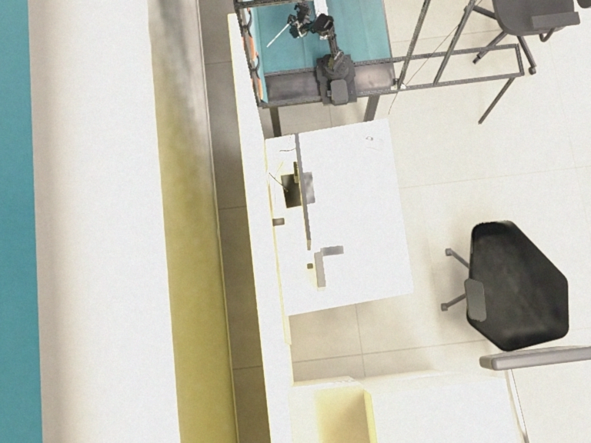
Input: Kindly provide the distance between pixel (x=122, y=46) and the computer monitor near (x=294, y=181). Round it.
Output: Roughly 1.4 meters
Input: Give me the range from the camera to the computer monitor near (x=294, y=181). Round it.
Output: Roughly 3.4 meters
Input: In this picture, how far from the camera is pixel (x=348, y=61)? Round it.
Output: Roughly 3.5 meters
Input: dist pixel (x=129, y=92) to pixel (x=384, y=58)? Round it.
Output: Roughly 1.8 meters
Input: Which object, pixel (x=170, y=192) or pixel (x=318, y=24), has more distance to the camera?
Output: Pixel (x=318, y=24)
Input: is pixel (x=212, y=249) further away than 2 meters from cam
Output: Yes
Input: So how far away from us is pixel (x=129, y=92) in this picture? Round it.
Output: Roughly 2.1 meters
